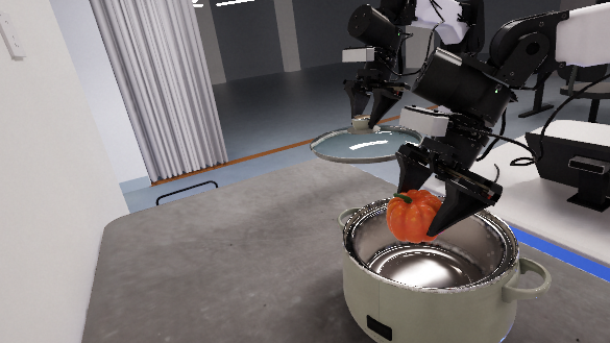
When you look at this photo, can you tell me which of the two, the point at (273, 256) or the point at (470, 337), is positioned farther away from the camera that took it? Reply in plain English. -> Seen from the camera, of the point at (273, 256) and the point at (470, 337) the further one is the point at (273, 256).
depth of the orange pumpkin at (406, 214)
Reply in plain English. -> The depth of the orange pumpkin at (406, 214) is 40.7 cm.
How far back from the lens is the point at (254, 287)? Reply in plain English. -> In this image, the depth of the point at (254, 287) is roughly 60.3 cm.
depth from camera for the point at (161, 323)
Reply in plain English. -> As far as I can tell, the point at (161, 323) is 55.2 cm from the camera.
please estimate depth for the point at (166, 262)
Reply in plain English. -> The point at (166, 262) appears at a camera distance of 71.7 cm.
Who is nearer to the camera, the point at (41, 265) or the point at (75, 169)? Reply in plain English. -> Between the point at (41, 265) and the point at (75, 169), the one closer to the camera is the point at (41, 265).
